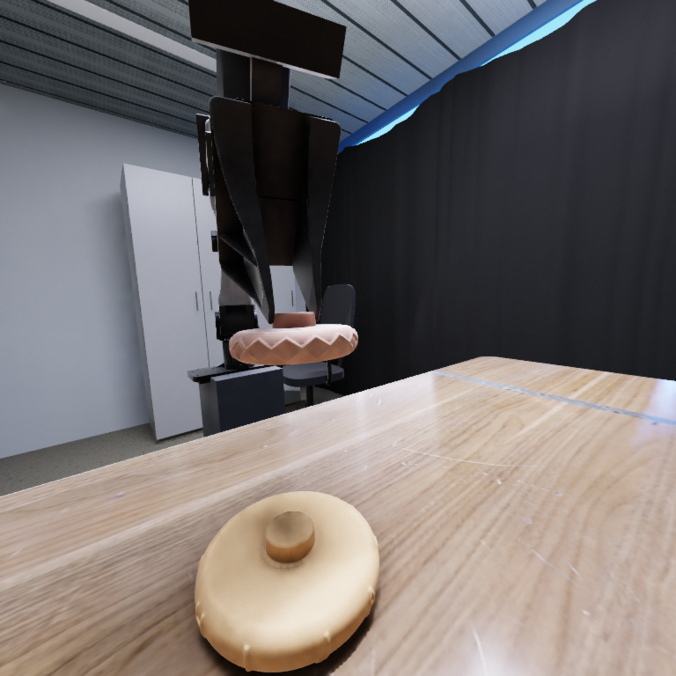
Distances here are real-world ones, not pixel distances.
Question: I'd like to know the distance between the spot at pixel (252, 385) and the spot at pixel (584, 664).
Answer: 554mm

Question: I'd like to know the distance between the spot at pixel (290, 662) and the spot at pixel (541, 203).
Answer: 1949mm

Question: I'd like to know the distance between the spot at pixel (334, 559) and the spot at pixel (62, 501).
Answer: 221mm

